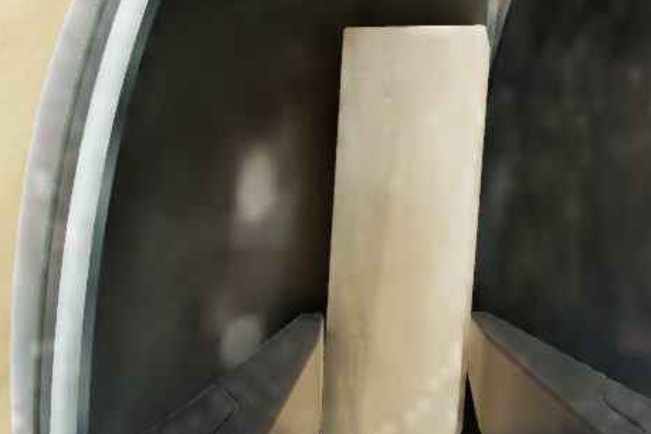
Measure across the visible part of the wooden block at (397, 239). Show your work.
Real size ≈ 2.5 cm
Edges: (332, 235), (475, 244)
Size in pixels = √((475 − 332)² + (244 − 235)²) = 143 px
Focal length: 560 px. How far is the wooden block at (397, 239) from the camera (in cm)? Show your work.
Distance from the camera = focal length × real size / size in pixels = 560 × 2.5 / 143 = 9.8 cm
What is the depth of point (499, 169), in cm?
11.4
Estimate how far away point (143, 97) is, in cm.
8.0
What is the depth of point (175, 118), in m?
0.09
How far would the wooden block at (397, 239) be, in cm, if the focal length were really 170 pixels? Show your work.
Distance from the camera = focal length × real size / size in pixels = 170 × 2.5 / 143 = 3.0 cm
